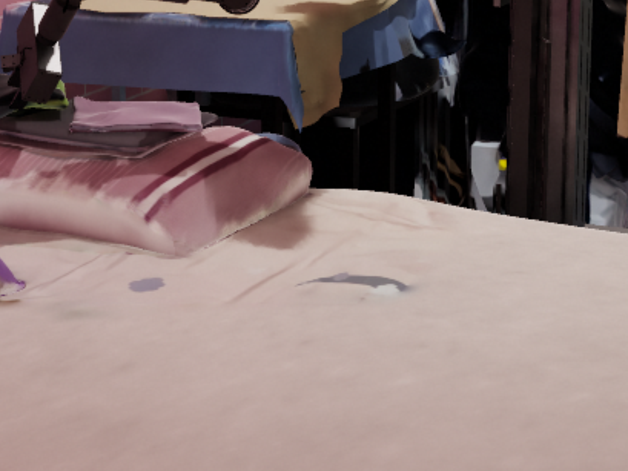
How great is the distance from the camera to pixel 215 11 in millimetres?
3717

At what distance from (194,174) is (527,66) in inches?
27.22

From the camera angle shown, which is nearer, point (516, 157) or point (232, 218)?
point (232, 218)

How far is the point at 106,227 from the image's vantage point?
3229 mm

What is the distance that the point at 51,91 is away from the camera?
132.27 inches

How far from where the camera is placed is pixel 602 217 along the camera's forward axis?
4985 millimetres

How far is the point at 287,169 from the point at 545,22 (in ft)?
1.873

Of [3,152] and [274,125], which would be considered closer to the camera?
[3,152]

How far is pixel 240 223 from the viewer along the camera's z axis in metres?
3.300

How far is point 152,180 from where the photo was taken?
10.699 ft

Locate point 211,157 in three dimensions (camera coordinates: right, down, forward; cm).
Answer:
(-17.5, -13.3, 334.3)

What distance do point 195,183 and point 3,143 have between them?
0.380m

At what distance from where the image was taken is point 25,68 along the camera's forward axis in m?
3.376

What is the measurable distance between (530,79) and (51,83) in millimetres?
878

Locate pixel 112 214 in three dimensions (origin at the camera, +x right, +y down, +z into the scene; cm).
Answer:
(-32.9, -3.5, 322.6)

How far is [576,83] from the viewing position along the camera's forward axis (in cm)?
358.9

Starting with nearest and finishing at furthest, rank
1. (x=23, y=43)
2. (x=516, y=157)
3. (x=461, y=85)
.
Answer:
(x=23, y=43), (x=516, y=157), (x=461, y=85)
